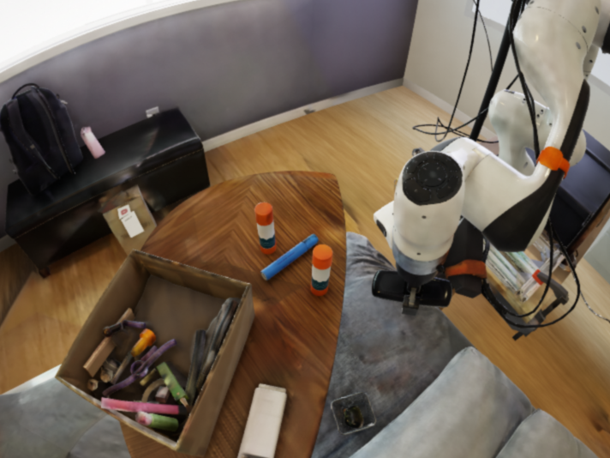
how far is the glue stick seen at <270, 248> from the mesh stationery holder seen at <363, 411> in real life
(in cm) My estimate is 58.9 cm.
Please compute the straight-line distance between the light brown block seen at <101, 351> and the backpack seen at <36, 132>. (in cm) Best guess: 154.2 cm.
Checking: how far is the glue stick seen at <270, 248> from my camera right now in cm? The camera is 58.6 cm from the glue stick seen at <270, 248>.
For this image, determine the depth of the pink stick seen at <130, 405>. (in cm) The camera is 33.4 cm from the pink stick seen at <130, 405>.
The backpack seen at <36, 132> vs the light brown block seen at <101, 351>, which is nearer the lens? The light brown block is closer to the camera.
